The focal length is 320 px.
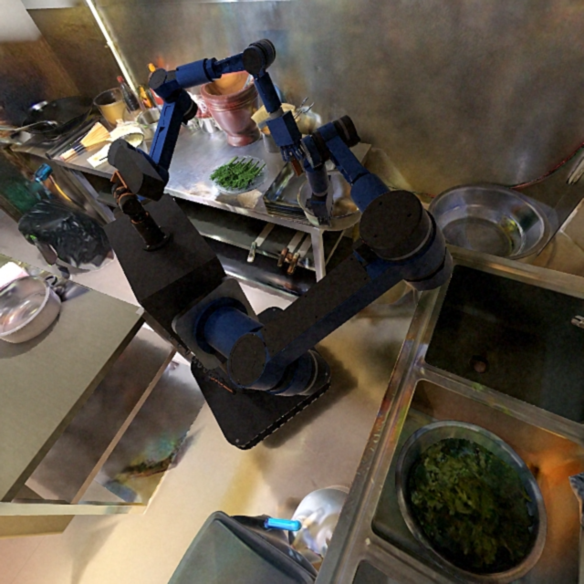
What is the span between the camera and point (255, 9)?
54.26 inches

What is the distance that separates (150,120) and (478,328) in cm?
211.9

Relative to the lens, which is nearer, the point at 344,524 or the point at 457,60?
the point at 344,524

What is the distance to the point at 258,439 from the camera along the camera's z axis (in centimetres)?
136.0

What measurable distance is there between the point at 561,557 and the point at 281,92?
6.463ft

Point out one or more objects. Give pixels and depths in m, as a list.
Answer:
- leafy greens (445, 485): 0.870 m
- black trash bag (63, 226): 2.109 m

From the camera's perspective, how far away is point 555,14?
3.238ft

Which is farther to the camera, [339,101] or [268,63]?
[339,101]

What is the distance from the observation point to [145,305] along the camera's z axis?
2.110 feet

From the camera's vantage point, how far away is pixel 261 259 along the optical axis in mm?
2118

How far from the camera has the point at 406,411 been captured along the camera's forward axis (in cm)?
86.3

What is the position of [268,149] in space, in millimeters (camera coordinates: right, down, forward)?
(-119, -728, 1618)

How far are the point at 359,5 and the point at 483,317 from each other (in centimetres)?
128.0

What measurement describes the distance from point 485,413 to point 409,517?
34.9 centimetres

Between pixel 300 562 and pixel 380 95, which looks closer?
pixel 300 562

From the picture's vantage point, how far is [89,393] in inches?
41.51

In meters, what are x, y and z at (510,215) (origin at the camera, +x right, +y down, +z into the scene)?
(0.994, -0.346, 1.443)

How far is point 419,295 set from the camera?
1.775m
